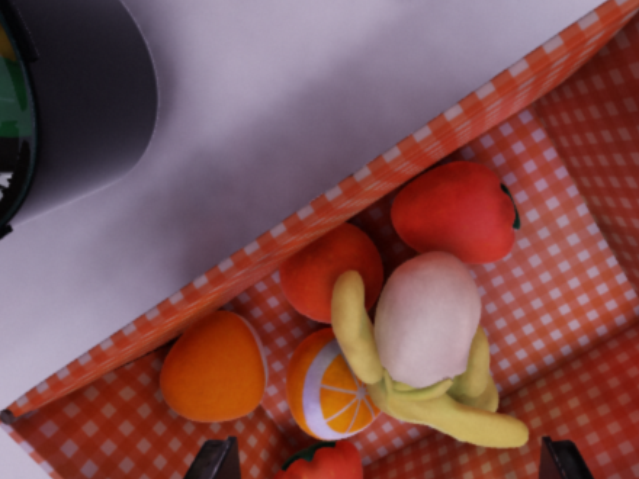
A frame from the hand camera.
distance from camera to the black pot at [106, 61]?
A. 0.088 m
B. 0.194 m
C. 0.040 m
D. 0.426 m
B.
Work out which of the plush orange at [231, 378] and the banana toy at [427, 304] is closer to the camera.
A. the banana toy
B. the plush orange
A.
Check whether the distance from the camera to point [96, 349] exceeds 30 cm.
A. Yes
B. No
B.
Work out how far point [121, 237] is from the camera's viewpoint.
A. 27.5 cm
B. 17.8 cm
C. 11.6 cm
A.
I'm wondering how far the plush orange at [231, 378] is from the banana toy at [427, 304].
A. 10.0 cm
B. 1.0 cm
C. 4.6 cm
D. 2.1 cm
A.
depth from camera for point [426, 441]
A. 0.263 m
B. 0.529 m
A.
